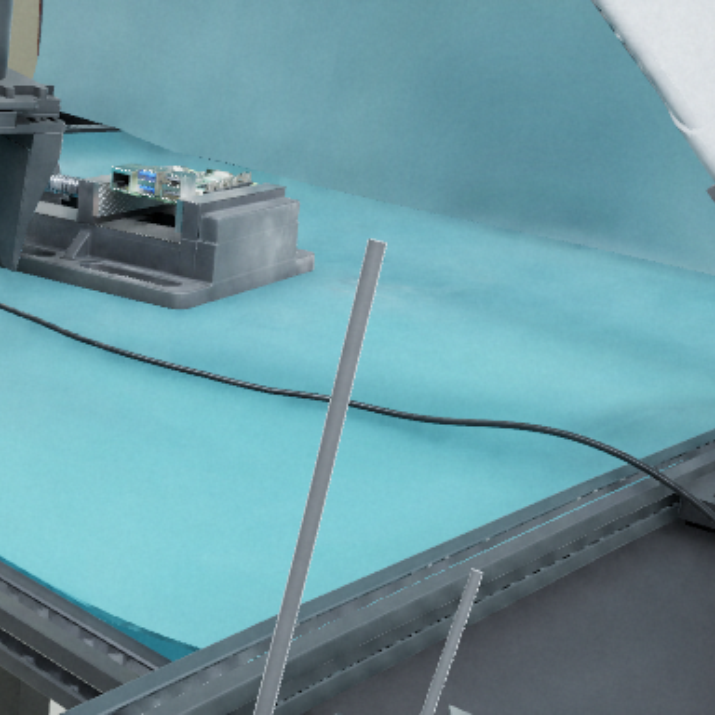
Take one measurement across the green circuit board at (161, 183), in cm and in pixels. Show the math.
Actual size ≈ 8.6 cm
Edges: (109, 182), (243, 187)
Size in pixels = √((243 - 109)² + (187 - 182)²) = 134 px
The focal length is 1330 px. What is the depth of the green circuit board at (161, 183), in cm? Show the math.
Depth = focal length × actual size / size in pixels = 1330 × 8.6 / 134 = 85.4 cm
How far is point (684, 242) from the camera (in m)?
0.998
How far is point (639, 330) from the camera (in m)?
0.801
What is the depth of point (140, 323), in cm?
72.1
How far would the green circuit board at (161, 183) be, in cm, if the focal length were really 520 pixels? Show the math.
Depth = focal length × actual size / size in pixels = 520 × 8.6 / 134 = 33.4 cm
